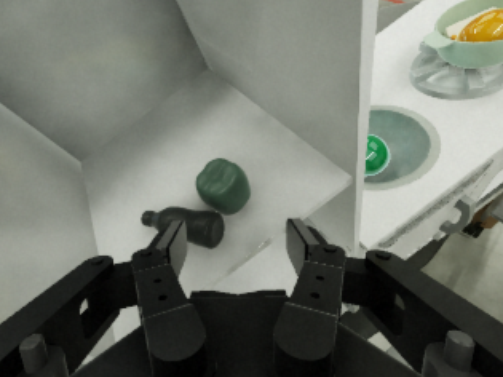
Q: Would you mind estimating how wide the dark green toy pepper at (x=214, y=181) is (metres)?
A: Something like 0.049 metres.
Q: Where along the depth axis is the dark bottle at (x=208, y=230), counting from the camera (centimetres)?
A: The camera is 20.2 centimetres from the dark bottle at (x=208, y=230).
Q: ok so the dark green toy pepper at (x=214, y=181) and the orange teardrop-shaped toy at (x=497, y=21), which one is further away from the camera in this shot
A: The orange teardrop-shaped toy.
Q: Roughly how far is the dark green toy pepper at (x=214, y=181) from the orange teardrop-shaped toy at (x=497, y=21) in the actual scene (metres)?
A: Looks like 0.406 metres.
